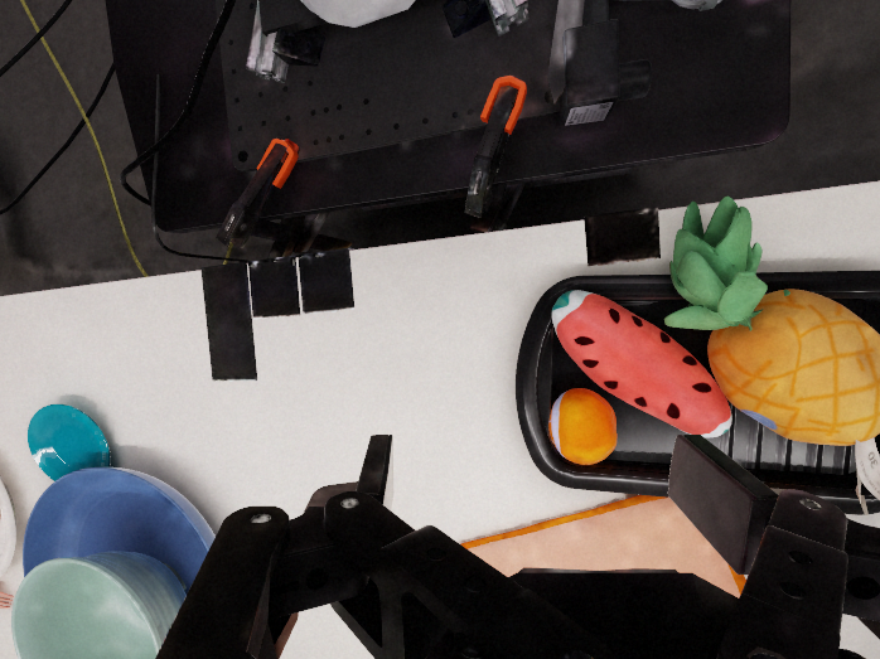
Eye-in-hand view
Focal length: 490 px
Distance from the fingertips to the pineapple plush toy located at (810, 379): 0.206 m.
Projected onto the approach axis, the distance from the fingertips to the watermelon toy located at (653, 378) comes to 0.157 m.
Pointing the fingers straight at point (741, 305) calls for a shift of 0.148 m to the right and 0.022 m up.
The orange rounded toy located at (579, 437) sits 0.186 m from the gripper's fingertips.
The TCP must translate sideways to align with the watermelon toy located at (653, 378), by 0.115 m to the right.
Point (678, 57) sits 0.370 m from the camera.
